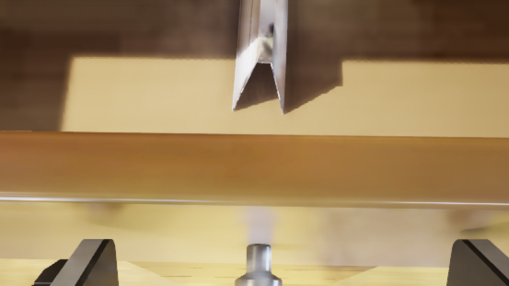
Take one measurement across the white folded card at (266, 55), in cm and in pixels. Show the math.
Actual size ≈ 2.3 cm
Endpoints: (236, 53), (286, 57)
Size in pixels = √((286 − 236)² + (57 − 53)²) = 50 px
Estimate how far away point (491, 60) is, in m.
0.226
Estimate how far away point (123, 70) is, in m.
0.225
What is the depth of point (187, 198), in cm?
9.4
